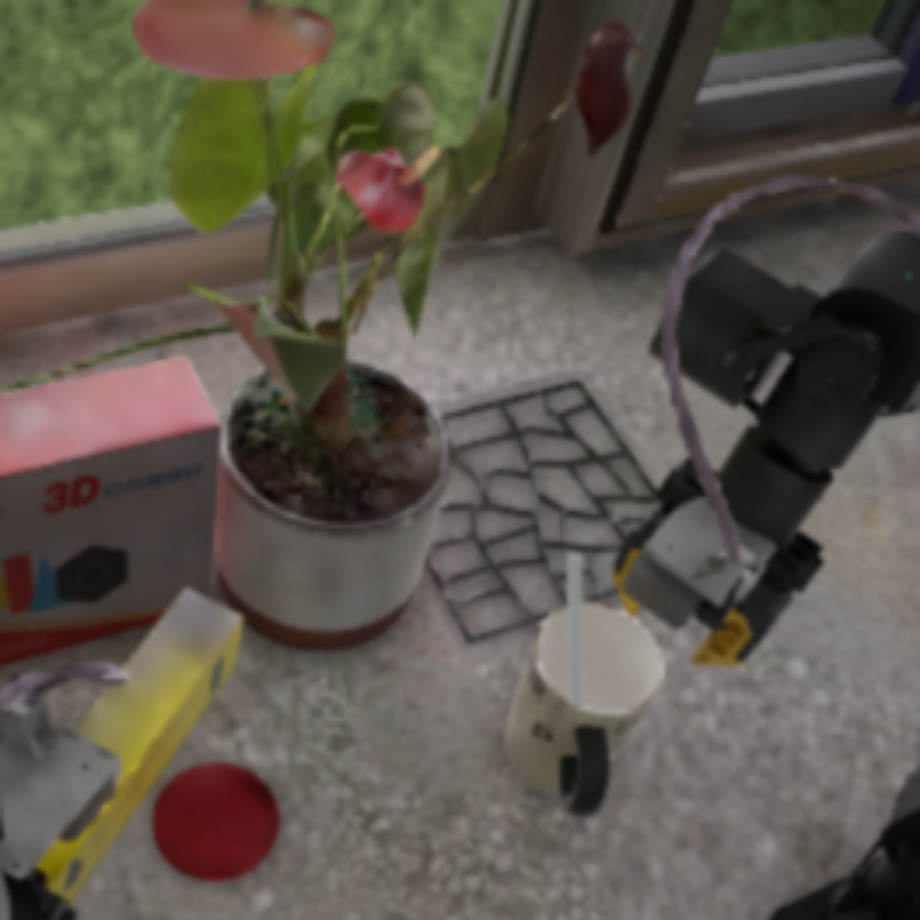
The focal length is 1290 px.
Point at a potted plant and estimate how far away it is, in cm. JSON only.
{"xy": [330, 463], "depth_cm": 91.1}
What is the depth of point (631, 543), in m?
0.774
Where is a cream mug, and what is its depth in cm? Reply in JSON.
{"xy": [617, 676], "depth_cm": 94.0}
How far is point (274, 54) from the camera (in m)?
0.653
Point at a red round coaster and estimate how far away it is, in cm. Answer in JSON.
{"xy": [225, 844], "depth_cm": 88.0}
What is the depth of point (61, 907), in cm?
57.4
